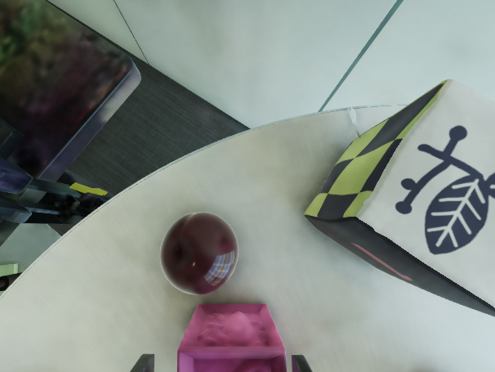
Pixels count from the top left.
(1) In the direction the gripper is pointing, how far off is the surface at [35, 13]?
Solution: 8.2 cm
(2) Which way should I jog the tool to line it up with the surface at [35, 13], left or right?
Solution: left
